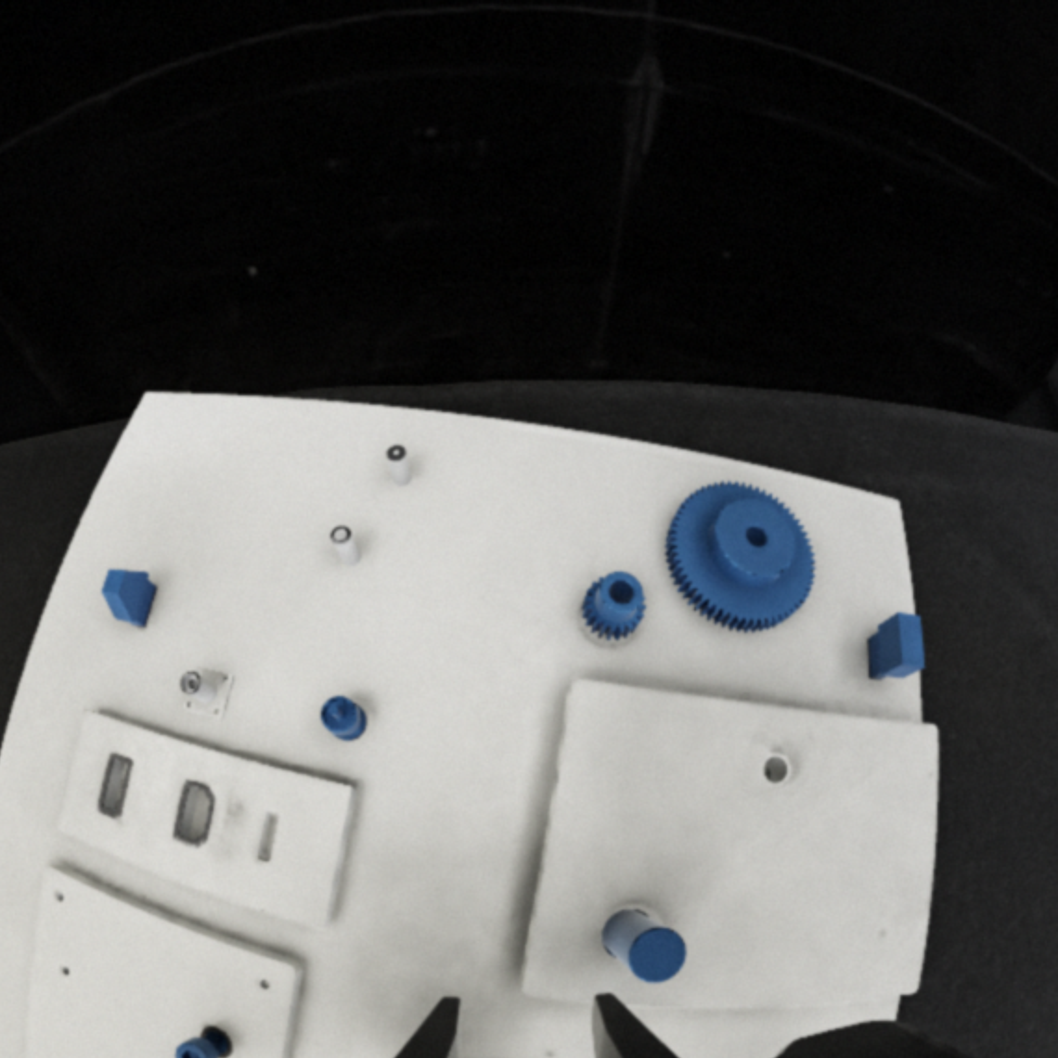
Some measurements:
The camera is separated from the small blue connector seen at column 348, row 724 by 19.0 cm.
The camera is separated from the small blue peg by 13.4 cm.
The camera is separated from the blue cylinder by 13.2 cm.
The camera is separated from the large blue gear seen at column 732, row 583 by 21.3 cm.
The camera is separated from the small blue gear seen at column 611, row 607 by 19.8 cm.
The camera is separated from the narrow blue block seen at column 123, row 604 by 19.7 cm.
